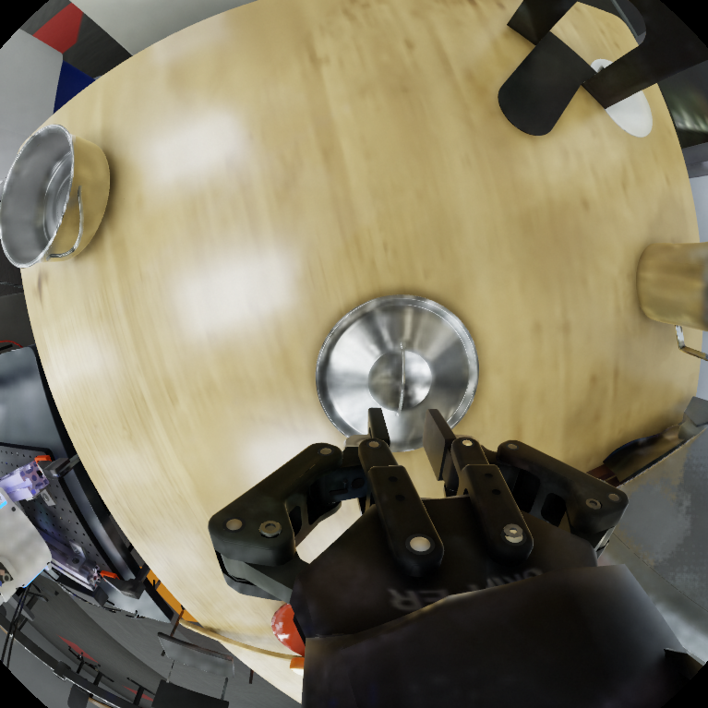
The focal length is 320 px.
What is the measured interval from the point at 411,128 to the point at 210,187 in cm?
15.1

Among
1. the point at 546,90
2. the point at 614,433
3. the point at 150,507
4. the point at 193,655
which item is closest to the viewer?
the point at 546,90

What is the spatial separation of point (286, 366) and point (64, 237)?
21.0 cm

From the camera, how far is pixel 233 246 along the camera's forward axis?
0.211 m

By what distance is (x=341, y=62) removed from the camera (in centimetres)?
17.4

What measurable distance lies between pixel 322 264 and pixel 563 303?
19.1cm

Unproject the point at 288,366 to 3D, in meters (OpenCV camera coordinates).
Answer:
(-0.048, 0.009, 0.232)

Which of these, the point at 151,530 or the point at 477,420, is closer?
the point at 477,420

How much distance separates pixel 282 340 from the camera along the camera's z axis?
8.95 inches

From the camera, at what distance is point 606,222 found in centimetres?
20.1

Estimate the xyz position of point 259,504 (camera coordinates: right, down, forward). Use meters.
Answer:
(-0.027, 0.043, 0.082)

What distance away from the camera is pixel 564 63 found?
0.160 meters

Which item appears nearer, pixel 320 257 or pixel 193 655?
pixel 320 257

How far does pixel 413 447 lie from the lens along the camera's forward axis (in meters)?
0.242

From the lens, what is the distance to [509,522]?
0.228 ft

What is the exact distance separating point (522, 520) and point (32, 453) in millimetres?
622

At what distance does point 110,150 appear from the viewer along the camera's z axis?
185mm
